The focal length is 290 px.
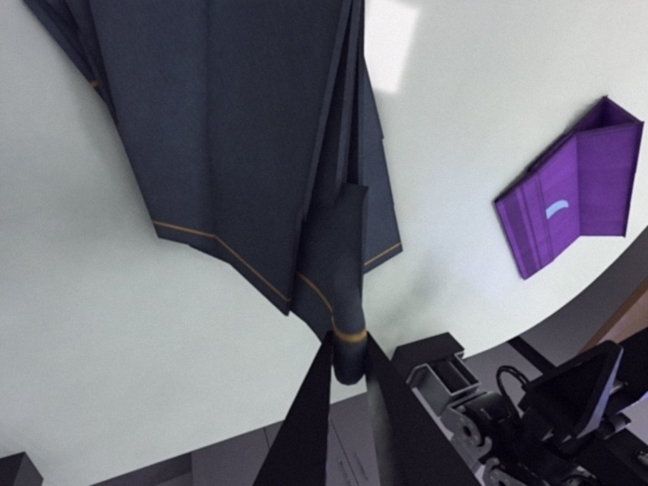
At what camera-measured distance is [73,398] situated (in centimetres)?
27.7

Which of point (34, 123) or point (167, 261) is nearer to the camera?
point (34, 123)

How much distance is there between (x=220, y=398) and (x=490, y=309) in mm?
504

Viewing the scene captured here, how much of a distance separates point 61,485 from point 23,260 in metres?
0.317

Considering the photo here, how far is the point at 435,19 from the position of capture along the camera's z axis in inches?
8.95

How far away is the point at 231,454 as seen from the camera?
1.574 meters

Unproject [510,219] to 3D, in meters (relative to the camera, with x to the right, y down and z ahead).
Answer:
(0.263, -0.033, 0.405)

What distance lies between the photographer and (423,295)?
0.435 meters

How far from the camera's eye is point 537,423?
0.853 feet

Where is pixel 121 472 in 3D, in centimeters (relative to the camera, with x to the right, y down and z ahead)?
(-25.8, 29.2, 36.6)

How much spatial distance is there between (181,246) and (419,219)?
25.6cm

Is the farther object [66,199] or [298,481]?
[66,199]

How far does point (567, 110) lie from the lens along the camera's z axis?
34.7 centimetres

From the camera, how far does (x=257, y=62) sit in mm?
116

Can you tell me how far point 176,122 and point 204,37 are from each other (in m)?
0.044

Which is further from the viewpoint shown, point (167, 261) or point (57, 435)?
point (57, 435)

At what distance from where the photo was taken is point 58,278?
215mm
